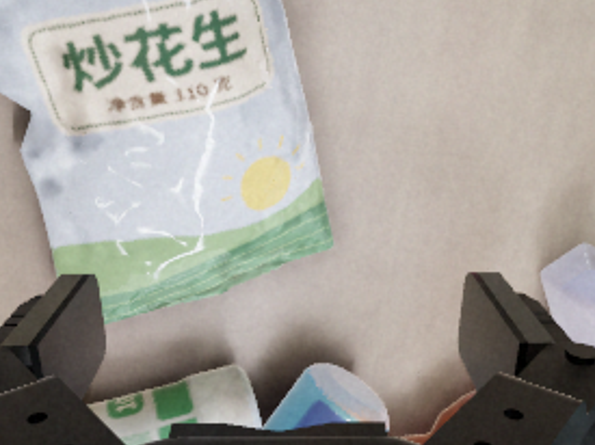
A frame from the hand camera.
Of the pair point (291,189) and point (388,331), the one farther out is point (388,331).
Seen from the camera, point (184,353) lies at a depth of 26.4 centimetres.
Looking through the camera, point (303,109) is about 22.8 centimetres away.
